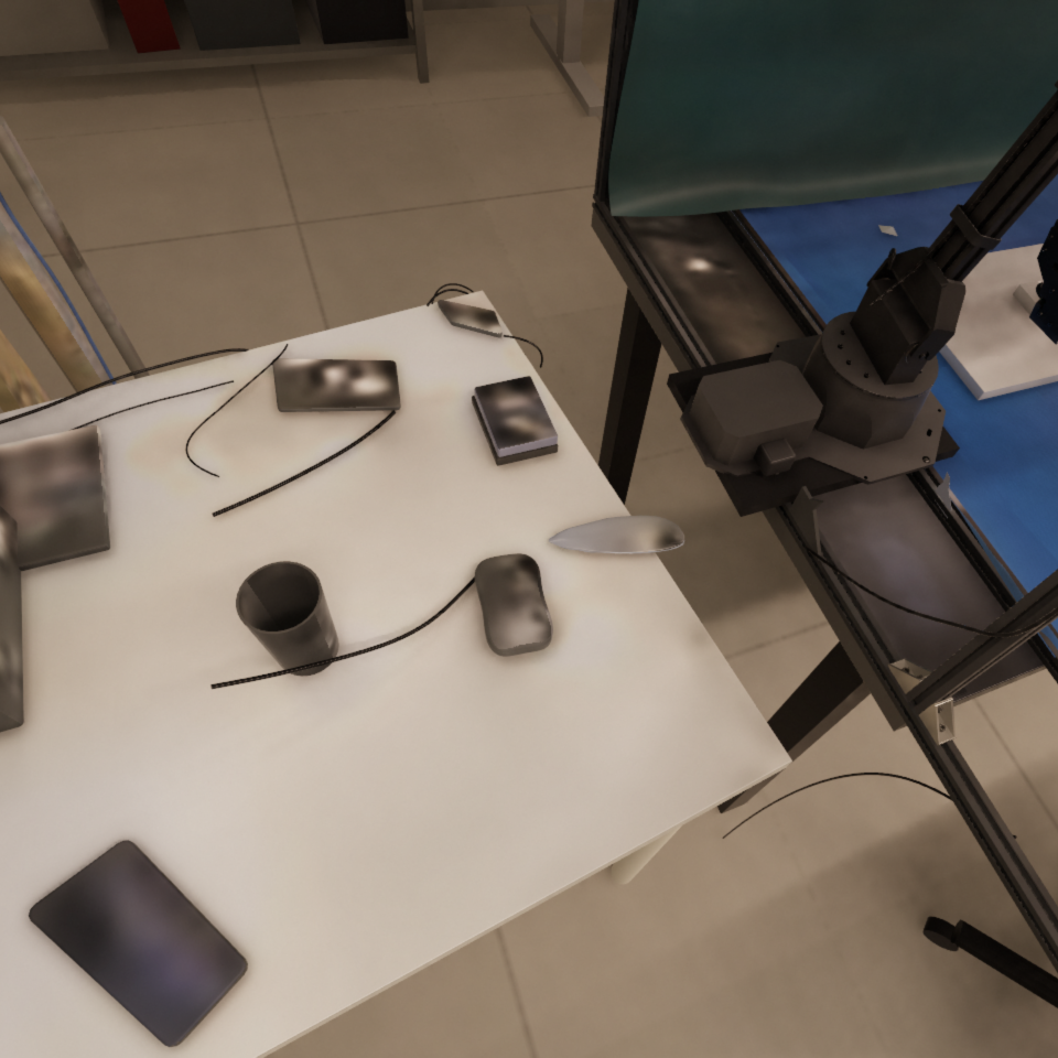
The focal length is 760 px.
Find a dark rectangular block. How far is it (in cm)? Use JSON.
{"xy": [525, 411], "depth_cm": 80.2}
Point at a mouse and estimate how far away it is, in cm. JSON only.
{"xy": [498, 581], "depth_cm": 68.6}
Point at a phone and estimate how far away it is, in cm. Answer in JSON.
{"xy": [150, 947], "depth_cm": 52.6}
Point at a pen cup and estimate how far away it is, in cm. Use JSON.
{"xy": [263, 606], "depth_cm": 62.1}
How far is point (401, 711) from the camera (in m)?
0.64
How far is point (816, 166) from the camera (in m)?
1.06
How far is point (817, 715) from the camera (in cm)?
91.0
